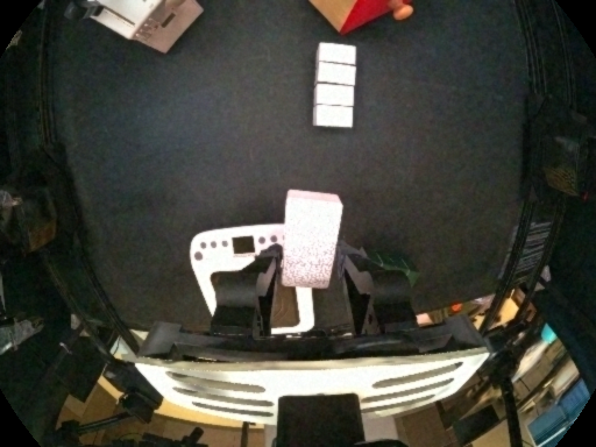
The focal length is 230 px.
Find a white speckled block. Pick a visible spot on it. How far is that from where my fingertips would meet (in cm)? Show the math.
Where the fingertips would meet: pixel (307, 247), depth ≈ 17.9 cm
White speckled block: pixel (312, 208), depth ≈ 15.2 cm
Forward = object depth - fingertip depth = 15.2 - 17.9 = -2.7 cm
Right of the fingertips ≈ 0.2 cm
Down from the fingertips ≈ -2.8 cm
Total distance = sqrt(forward^2 + right^2 + down^2) = sqrt((-2.7)^2 + 0.2^2 + (-2.8)^2) = 3.9 cm
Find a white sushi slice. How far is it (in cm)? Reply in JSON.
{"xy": [347, 75], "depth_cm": 19.8}
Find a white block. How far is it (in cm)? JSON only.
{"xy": [338, 115], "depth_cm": 21.5}
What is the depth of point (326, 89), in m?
0.204
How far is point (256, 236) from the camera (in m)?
0.278
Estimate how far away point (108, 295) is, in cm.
35.7
